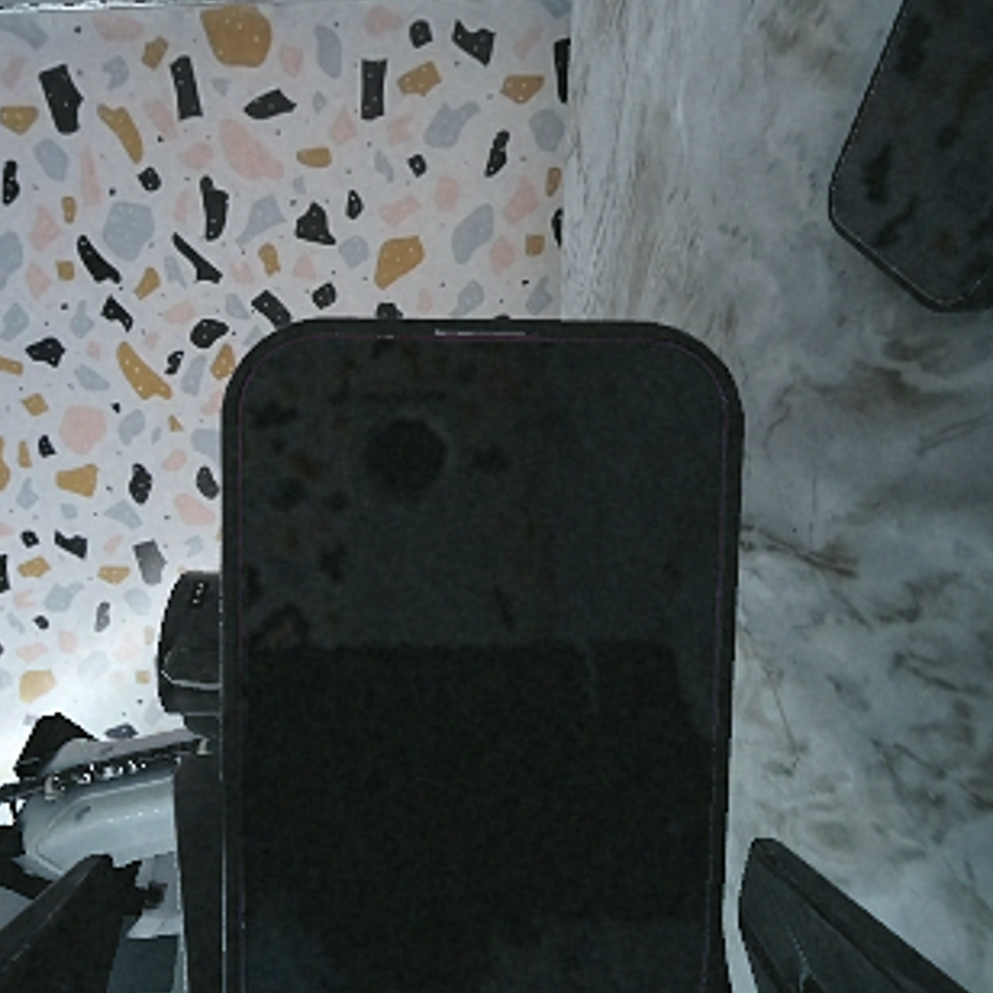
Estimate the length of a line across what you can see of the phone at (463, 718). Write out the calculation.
Actual size ≈ 7.0 cm
Endpoints: (238, 718), (714, 718)
Size in the image = 714 - 238 = 476 px
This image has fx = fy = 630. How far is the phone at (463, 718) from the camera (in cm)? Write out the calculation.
Depth = focal length × actual size / size in the image = 630 × 7.0 / 476 = 9.3 cm
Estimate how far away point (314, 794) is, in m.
0.09
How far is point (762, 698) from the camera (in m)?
0.27
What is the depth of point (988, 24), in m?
0.14
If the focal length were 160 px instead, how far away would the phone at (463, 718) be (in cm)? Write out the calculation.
Depth = focal length × actual size / size in the image = 160 × 7.0 / 476 = 2.4 cm
